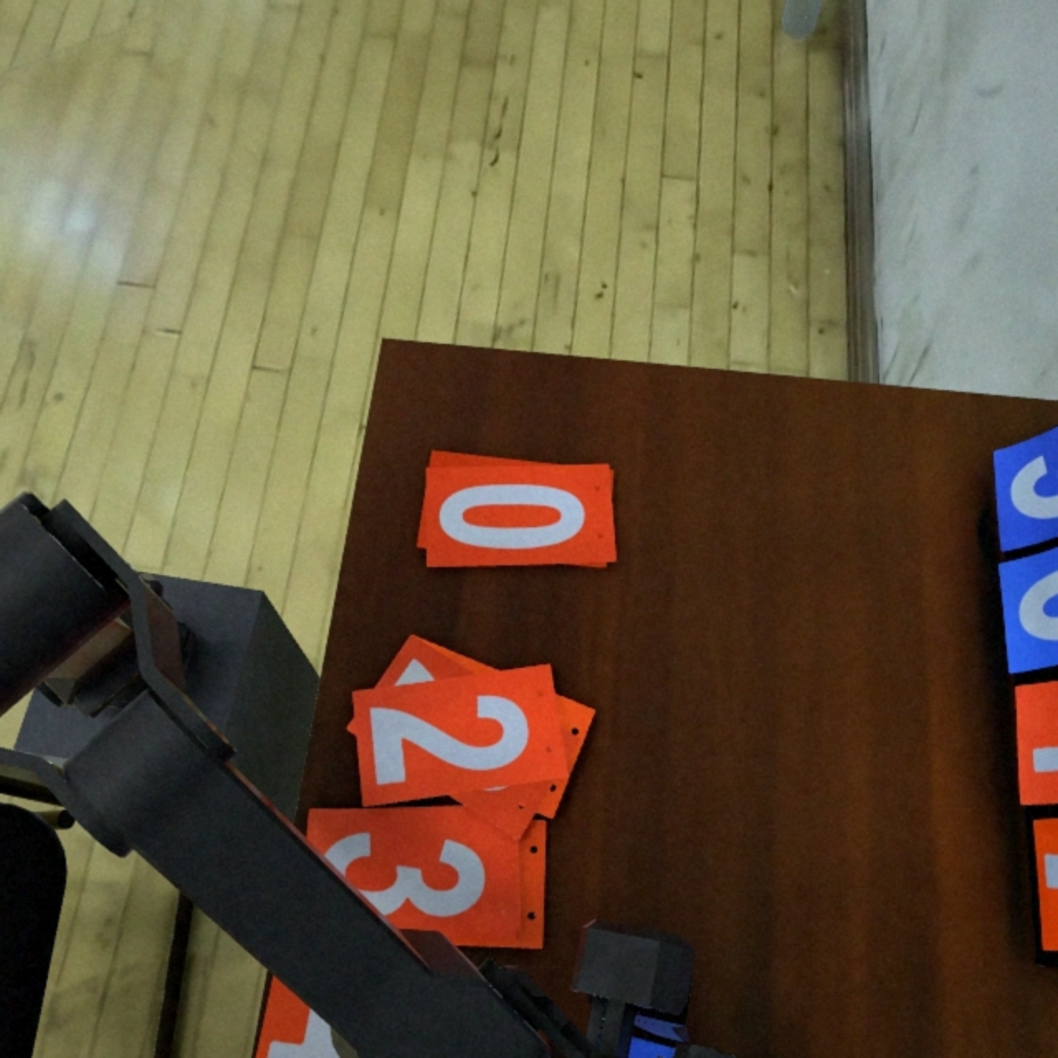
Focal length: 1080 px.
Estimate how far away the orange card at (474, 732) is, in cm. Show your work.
Actual size ≈ 13.8 cm
Edges: (357, 749), (558, 720)
Size in pixels = √((558 - 357)² + (749 - 720)²) = 203 px
Distance = focal length × actual size / size in pixels = 1080 × 13.8 / 203 = 73.4 cm
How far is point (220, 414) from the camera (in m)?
1.696
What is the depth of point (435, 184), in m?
1.875
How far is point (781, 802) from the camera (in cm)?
72.8
